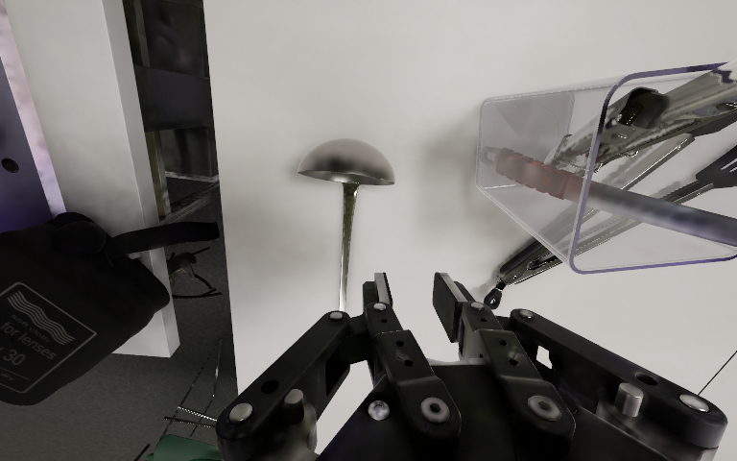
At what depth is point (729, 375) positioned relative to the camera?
1.464 ft

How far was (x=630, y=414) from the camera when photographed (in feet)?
0.26

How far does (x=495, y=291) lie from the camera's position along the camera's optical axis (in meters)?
0.34

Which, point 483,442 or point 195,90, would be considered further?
point 195,90

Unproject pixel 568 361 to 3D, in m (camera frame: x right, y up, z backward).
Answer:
(0.069, -0.045, -0.097)

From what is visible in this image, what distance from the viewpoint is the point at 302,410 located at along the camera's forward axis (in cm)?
7.7

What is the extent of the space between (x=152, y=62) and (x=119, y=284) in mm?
743

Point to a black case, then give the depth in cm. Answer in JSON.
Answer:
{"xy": [51, 287], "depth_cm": 24.9}

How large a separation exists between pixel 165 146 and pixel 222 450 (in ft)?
3.23

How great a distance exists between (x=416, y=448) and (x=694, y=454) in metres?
0.07

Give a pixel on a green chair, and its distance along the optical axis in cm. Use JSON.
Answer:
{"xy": [180, 449], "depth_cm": 93.7}

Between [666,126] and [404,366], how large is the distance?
8.47 inches

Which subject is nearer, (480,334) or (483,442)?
(483,442)

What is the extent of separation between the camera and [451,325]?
0.13m

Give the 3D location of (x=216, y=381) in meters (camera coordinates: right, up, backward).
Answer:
(-0.791, -0.786, -1.452)

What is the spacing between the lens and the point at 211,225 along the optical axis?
367mm

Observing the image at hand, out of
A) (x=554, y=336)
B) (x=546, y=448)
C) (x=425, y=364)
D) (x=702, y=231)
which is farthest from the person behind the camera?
(x=702, y=231)

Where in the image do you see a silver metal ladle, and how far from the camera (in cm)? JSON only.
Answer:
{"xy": [357, 170], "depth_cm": 21.7}

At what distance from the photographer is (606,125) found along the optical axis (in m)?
0.13

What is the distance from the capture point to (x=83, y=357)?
28.1 cm
